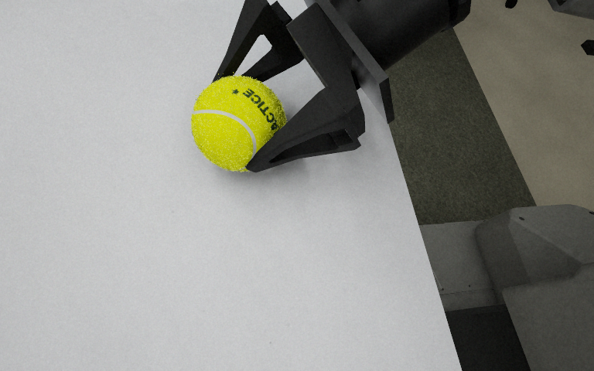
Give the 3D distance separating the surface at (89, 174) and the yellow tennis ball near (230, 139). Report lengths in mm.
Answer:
113 mm.
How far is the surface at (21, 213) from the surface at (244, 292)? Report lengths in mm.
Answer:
155 mm.
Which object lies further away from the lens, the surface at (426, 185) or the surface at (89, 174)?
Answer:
The surface at (426, 185).
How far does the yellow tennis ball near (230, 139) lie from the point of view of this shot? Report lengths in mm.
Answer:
198 mm.
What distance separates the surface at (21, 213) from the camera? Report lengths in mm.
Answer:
208 mm.
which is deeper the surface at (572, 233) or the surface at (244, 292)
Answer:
The surface at (572, 233).
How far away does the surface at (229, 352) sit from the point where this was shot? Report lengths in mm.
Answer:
194 mm.
